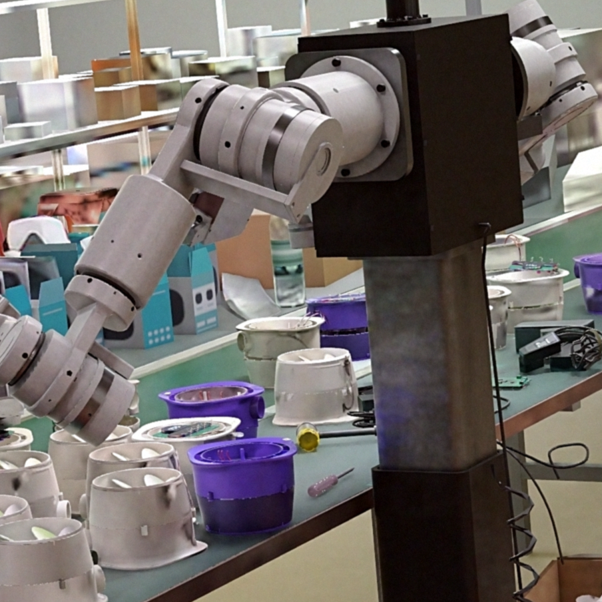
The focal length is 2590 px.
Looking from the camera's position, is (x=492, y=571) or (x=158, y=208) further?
(x=492, y=571)

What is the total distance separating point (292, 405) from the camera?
3.99 m

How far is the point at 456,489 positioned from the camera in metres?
3.35

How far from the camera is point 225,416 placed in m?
3.73

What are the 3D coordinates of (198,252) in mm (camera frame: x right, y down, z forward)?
(-196, -92, 4942)

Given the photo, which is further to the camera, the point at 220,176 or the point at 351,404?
the point at 351,404

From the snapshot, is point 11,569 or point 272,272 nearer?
point 11,569

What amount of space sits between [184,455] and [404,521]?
0.31 meters

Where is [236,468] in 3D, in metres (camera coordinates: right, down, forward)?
(-0.083, 0.213, 3.294)

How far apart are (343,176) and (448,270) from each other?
20.7 centimetres

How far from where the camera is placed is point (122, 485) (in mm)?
3276

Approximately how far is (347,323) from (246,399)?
81.9 centimetres

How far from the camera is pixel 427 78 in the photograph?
321.9cm

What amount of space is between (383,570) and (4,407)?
1.790 feet

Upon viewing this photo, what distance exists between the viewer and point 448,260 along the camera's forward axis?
3320mm

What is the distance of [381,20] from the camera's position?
3336 millimetres

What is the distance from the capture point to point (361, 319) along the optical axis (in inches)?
178.94

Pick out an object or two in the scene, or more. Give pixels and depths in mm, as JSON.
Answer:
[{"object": "purple fan housing", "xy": [225, 477], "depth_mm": 3300}, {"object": "white housing", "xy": [141, 503], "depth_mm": 3189}]
